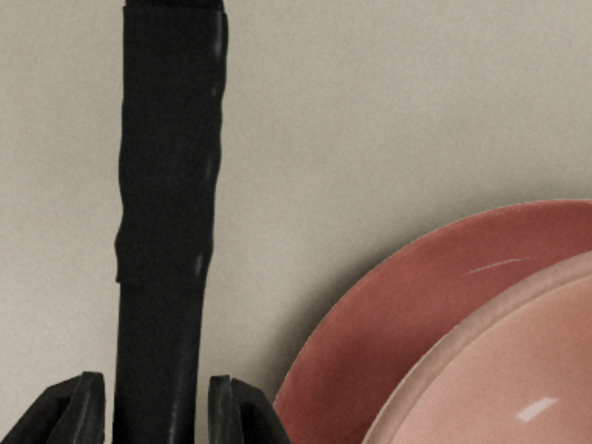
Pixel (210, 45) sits 14 cm from the camera.
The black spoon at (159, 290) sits 12 cm from the camera.
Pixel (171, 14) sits 14 cm from the camera.
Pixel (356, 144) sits 23 cm from the camera.
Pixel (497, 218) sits 21 cm from the camera.
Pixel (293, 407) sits 20 cm from the camera.
